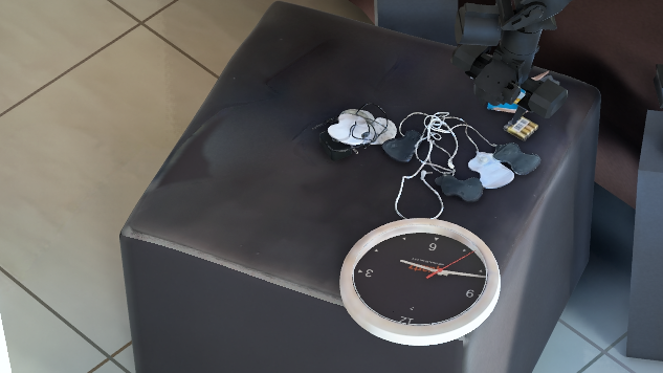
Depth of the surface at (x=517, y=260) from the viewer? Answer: 14.3 feet
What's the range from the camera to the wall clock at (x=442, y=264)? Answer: 13.8 feet
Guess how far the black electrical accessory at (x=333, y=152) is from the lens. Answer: 14.5 feet
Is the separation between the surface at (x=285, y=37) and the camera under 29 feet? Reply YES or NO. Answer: YES
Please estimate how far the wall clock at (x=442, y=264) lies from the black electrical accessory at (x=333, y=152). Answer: 1.0 feet
